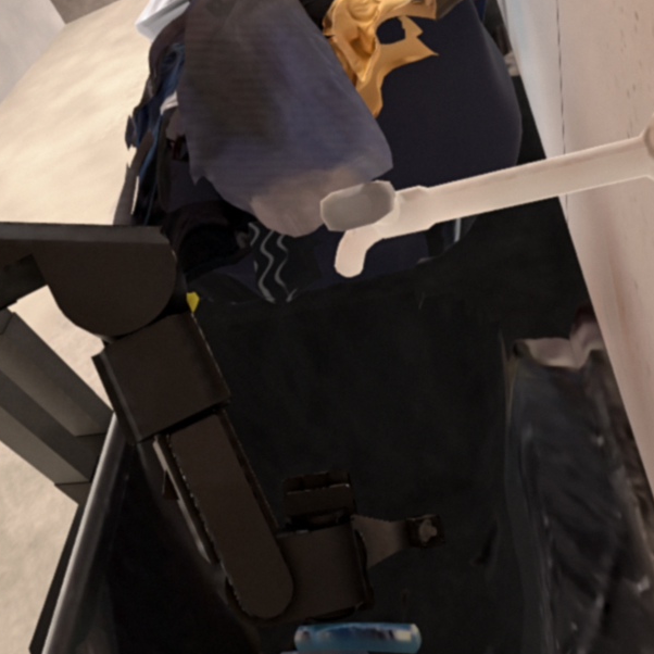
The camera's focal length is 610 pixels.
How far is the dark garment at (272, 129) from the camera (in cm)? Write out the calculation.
True size: about 16.2 cm
Endpoints: (207, 179), (346, 74)
Apparent size = sqrt((346 - 207)^2 + (179 - 74)^2) = 174 px
Depth = focal length * true size / apparent size = 610 * 16.2 / 174 = 56.8 cm
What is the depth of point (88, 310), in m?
0.478
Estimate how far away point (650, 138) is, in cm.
25.1
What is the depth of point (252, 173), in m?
0.563
